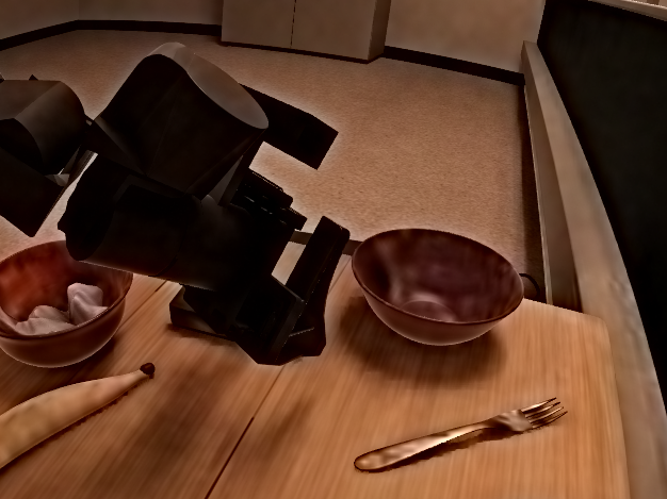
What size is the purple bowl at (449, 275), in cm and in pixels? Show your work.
True span ~ 15.1 cm
Edge pixels: (352, 271), (519, 304)
Apparent span = sqrt((519 - 352)**2 + (304 - 271)**2) = 170 px
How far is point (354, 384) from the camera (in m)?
0.455
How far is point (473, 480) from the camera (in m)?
0.390
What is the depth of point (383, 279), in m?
0.549
